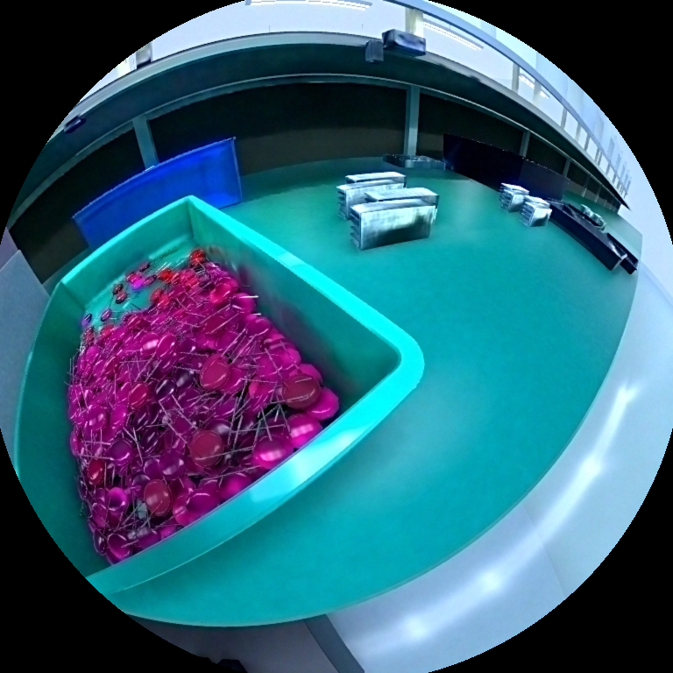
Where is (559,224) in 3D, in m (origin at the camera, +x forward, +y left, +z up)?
(0.337, -0.510, 0.255)

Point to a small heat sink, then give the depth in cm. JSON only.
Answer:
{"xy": [404, 214], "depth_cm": 21.6}

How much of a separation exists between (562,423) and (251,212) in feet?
1.461

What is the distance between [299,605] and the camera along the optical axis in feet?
0.201

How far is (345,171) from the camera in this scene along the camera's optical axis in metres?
0.478

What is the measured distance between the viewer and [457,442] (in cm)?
11.3

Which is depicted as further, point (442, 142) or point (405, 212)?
point (442, 142)

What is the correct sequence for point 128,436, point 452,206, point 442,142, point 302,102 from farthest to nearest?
point 442,142 → point 302,102 → point 452,206 → point 128,436

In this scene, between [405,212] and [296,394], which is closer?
[296,394]

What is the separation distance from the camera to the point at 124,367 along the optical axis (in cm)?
13.3

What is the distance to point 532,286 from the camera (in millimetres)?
198

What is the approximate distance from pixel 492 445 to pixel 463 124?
3.609ft

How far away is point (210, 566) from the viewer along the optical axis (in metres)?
0.071

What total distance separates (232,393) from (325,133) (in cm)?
74.8

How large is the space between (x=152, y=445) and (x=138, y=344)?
3.61 inches

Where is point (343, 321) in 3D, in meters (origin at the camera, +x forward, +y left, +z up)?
(0.096, -0.003, 0.006)

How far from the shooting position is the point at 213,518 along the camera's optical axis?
1.80 inches

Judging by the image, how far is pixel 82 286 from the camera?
7.53 inches
